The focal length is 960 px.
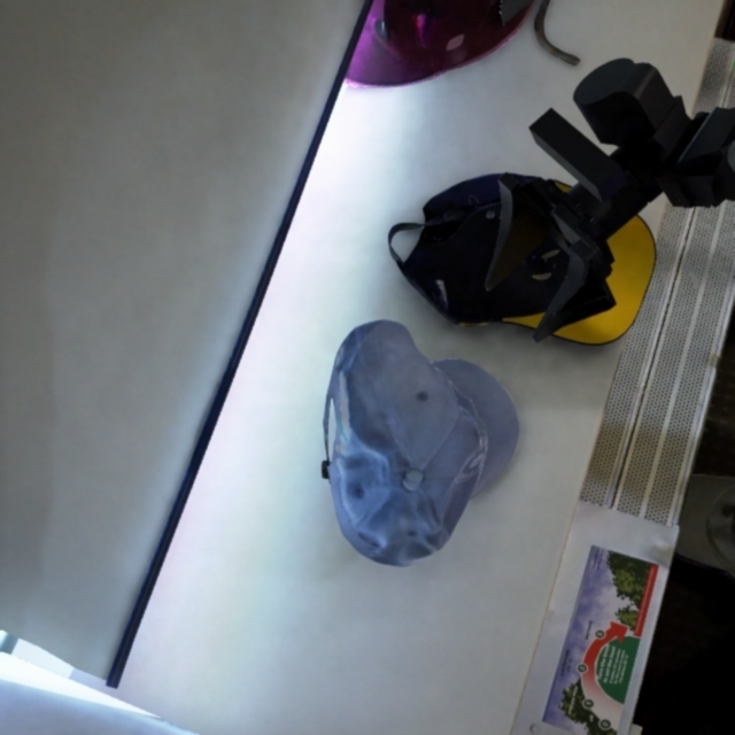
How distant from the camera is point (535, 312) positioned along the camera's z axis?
1.04m

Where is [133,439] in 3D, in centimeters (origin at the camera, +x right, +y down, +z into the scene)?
(-20.7, 6.4, 84.9)

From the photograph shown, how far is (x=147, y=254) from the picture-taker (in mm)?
800

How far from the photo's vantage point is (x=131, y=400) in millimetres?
829

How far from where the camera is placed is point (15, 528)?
0.70 metres

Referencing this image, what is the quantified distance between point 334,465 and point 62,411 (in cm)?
23.3

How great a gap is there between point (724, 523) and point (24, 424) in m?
1.31

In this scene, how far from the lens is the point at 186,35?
0.77 meters

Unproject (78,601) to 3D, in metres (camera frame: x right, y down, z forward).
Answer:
(-0.246, 0.199, 0.815)

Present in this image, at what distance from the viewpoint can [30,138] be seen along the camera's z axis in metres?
0.62

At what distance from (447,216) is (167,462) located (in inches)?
16.68

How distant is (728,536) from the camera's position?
163.8 centimetres

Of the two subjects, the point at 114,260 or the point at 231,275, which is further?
the point at 231,275

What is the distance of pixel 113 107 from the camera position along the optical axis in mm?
701

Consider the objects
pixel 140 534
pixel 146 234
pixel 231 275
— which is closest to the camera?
pixel 146 234

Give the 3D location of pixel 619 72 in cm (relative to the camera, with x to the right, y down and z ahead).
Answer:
(21.1, -24.7, 80.3)

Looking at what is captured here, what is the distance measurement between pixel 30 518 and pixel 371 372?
0.29 m

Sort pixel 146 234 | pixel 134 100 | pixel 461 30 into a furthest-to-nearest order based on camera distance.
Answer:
pixel 461 30 → pixel 146 234 → pixel 134 100

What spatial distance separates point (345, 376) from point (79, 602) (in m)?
0.30

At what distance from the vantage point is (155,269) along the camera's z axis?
0.82 metres

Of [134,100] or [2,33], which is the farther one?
[134,100]

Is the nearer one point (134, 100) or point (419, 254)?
point (134, 100)

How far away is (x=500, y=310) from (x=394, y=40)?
0.41 m
